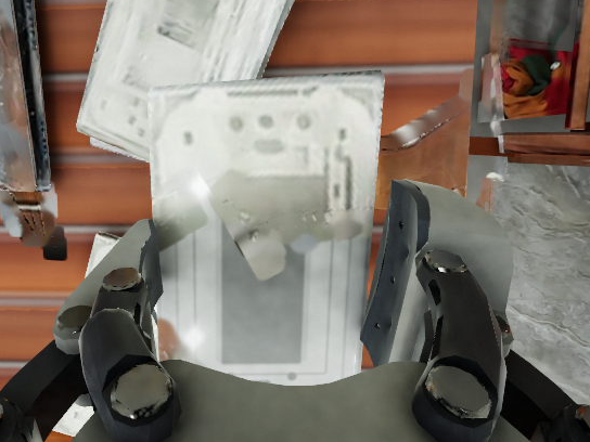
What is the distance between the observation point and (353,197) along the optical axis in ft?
0.415

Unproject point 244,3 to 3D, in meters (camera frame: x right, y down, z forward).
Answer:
(-0.023, -0.095, 0.154)

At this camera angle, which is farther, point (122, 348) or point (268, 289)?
point (268, 289)

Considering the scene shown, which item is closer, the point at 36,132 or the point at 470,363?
the point at 470,363

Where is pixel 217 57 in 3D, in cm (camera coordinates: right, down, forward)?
(-3.6, -7.3, 15.8)

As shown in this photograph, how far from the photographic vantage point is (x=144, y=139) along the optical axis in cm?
16.2

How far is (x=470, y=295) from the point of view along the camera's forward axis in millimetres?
73

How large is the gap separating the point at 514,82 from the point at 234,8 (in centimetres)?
67.4

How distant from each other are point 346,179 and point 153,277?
0.223 feet

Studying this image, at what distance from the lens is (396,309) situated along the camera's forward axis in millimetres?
113

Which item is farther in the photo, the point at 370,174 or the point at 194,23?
the point at 194,23

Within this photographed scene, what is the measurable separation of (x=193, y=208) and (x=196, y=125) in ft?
0.088

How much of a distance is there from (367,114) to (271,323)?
0.251 ft

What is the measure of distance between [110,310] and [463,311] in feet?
0.194

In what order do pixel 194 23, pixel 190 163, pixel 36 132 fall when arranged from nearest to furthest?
pixel 190 163 < pixel 194 23 < pixel 36 132

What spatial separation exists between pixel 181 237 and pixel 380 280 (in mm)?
64

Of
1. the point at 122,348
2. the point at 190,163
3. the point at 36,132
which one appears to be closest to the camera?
the point at 122,348

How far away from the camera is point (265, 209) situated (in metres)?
0.122

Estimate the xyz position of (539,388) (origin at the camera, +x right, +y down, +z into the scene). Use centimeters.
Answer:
(4.5, 3.1, 8.2)

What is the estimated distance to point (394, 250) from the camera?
114mm

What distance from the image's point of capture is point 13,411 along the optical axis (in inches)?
2.27

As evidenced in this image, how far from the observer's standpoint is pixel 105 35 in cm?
15.0

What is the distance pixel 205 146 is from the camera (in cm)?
11.4
